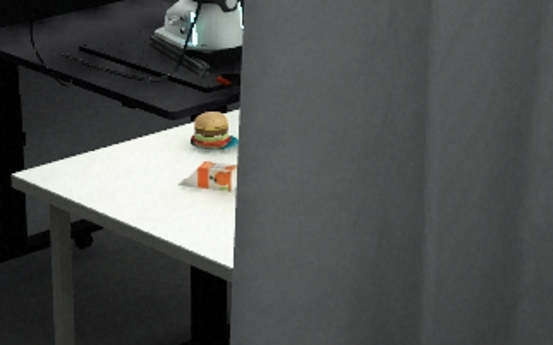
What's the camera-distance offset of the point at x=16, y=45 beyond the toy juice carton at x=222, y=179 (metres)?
0.9 m
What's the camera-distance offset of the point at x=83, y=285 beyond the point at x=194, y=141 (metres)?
1.3 m
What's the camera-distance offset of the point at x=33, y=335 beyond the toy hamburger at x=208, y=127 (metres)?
1.0 m
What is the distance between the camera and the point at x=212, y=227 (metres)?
2.8 m
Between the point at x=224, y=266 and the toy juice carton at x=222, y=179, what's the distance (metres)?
0.3 m
